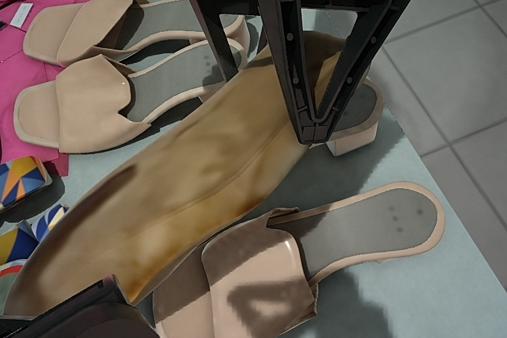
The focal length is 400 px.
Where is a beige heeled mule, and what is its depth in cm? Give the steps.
Pixel: (242, 303)
Endpoints: (157, 330), (432, 192)
Size in the image = sqrt((432 - 157)**2 + (330 - 192)**2) = 308 px
True size ~ 23.7 cm
Depth = focal length * true size / size in the image = 400 * 23.7 / 308 = 30.8 cm
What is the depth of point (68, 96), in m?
0.398
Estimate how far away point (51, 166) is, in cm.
38.7
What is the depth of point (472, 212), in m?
1.114
